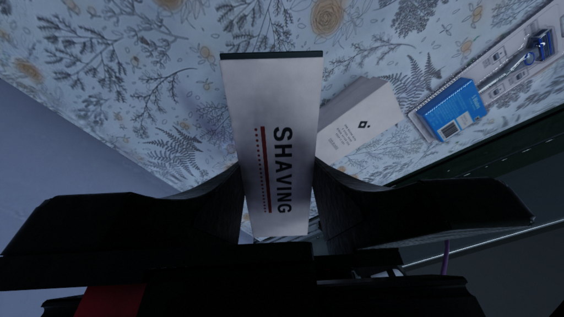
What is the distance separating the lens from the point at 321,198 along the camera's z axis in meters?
0.12

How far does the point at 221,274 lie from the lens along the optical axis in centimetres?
2.9

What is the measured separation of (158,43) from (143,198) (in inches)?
9.95

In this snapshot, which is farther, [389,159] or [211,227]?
[389,159]

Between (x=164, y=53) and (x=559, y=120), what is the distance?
2.193 feet

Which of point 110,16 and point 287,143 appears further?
point 110,16

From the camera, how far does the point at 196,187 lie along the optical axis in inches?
3.35

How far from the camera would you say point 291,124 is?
0.11 meters

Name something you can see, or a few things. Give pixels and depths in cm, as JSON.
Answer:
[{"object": "shaving razor box", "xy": [275, 97], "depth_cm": 9.9}, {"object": "packaged shaving razor", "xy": [434, 117], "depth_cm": 25.4}]

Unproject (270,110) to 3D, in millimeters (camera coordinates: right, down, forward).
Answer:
(-7, -30, 103)

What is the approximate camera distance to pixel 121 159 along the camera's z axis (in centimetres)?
32.7

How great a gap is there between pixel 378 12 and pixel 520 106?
0.31 metres

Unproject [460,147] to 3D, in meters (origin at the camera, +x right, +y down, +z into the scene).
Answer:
(0.346, -0.021, 0.321)

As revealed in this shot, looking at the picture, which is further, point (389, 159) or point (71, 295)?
point (389, 159)

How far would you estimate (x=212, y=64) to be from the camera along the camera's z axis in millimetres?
220

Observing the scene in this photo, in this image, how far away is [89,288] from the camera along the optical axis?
2.8 centimetres

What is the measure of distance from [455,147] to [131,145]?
59.3 centimetres

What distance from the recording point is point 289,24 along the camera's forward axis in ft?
0.66
